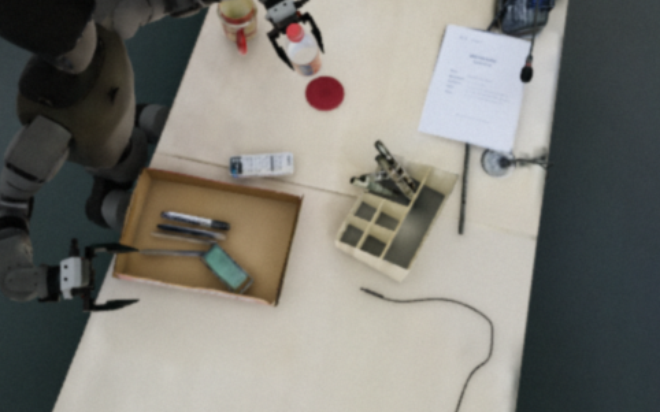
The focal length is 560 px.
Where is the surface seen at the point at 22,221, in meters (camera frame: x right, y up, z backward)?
(-0.540, -0.026, -0.986)

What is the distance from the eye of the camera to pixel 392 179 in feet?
3.841

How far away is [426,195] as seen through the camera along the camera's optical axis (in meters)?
1.200

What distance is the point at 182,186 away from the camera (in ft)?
3.935

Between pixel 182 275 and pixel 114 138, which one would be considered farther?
pixel 182 275

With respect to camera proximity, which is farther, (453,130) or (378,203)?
(453,130)

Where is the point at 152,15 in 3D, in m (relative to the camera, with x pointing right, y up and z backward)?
(-0.337, 0.362, -1.060)

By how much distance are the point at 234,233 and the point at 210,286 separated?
0.393 feet

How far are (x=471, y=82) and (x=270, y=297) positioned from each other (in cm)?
66.0

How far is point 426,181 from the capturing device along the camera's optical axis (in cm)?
118.8

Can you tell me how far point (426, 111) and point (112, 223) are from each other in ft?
2.467

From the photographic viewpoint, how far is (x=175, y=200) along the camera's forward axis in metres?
1.190

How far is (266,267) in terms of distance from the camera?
1.145m

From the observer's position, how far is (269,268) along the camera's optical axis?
45.06 inches

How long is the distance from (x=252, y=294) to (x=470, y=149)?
0.563 metres

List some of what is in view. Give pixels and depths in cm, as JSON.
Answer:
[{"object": "red patterned mug", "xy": [234, 26], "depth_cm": 124.7}, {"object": "clear water bottle", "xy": [311, 60], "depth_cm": 110.1}, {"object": "beige desk organiser", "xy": [379, 244], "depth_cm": 116.5}, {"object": "white paper sheet", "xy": [478, 115], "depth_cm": 124.6}, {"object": "white remote control", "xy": [255, 170], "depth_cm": 119.1}, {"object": "green whiteboard eraser", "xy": [212, 260], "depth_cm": 111.6}]

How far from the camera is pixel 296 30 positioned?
100.1 centimetres

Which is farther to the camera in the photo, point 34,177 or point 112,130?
point 112,130
